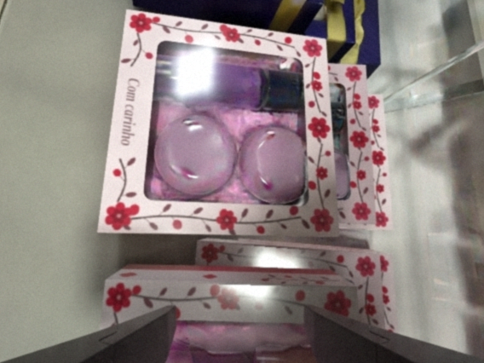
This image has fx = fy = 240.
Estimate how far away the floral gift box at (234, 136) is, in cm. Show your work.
Actual span ~ 16.5 cm
Edge pixels: (111, 120), (333, 149)
Span in the image = sqrt((333 - 111)**2 + (149 - 120)**2) = 224 px
Depth = focal length * actual span / span in the image = 240 * 16.5 / 224 = 17.7 cm
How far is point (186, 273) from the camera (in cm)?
17.7
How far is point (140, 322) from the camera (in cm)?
8.4
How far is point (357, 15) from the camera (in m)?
0.326
